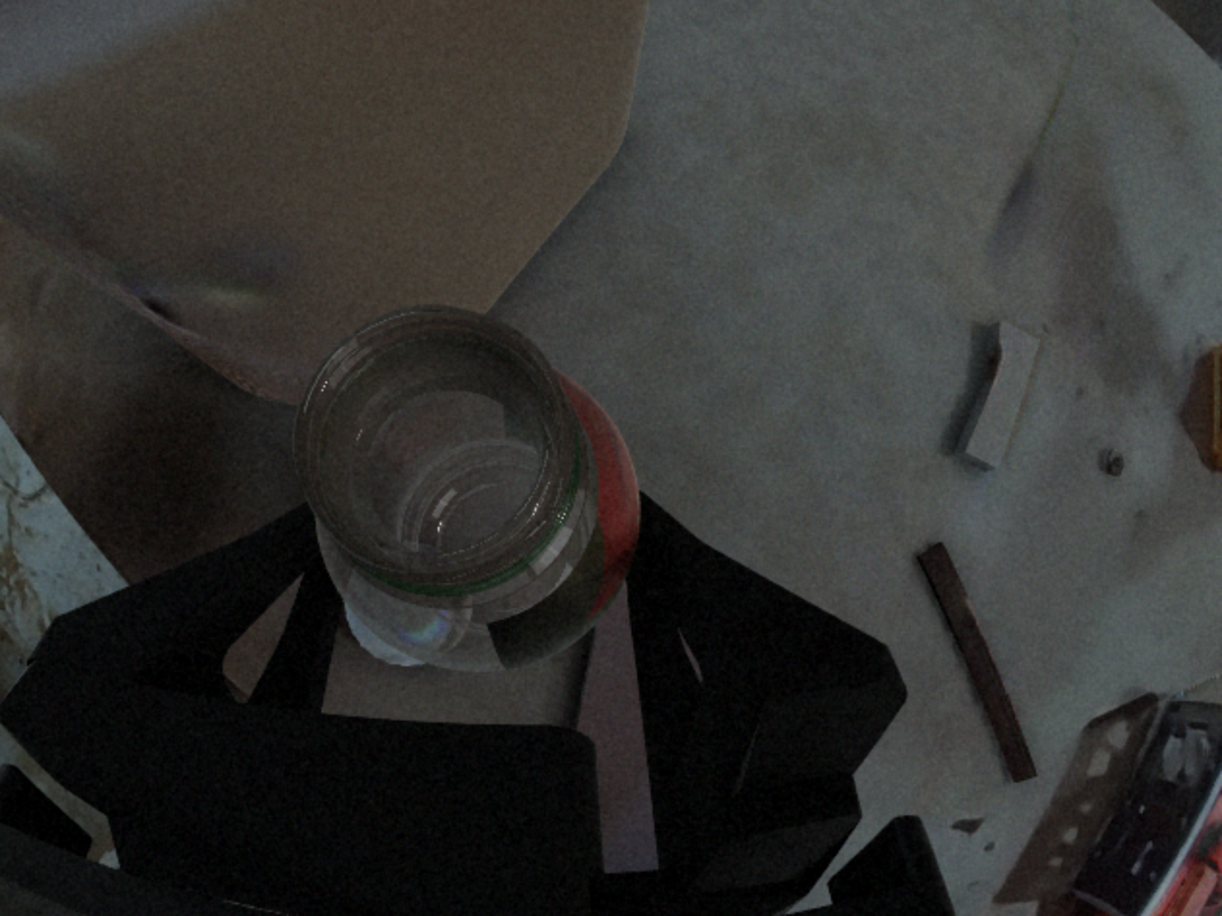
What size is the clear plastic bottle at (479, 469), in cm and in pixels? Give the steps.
Real span: about 4.9 cm
Edges: (346, 602), (571, 378)
Span in pixels = sqrt((571 - 346)^2 + (602 - 378)^2) = 317 px
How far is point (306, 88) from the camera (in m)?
0.117
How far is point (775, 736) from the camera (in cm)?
6.1
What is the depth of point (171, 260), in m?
0.148
